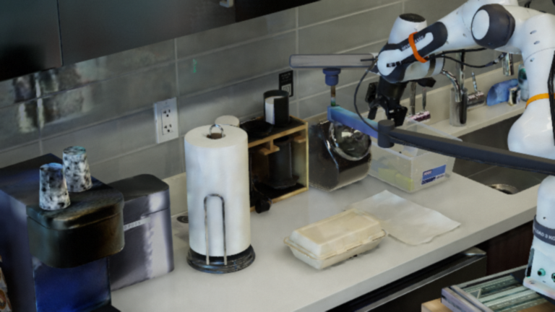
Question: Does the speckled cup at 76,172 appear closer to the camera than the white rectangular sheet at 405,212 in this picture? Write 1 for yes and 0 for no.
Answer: 1

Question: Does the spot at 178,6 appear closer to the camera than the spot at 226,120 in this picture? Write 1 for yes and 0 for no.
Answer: 1

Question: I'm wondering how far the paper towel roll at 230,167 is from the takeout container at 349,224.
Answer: 1.2 feet

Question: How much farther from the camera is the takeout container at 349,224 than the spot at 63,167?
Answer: 1.6 feet

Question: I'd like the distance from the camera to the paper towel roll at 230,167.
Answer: 9.9 feet

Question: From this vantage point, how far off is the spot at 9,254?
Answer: 9.3 feet

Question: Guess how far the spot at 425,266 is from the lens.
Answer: 10.5 feet

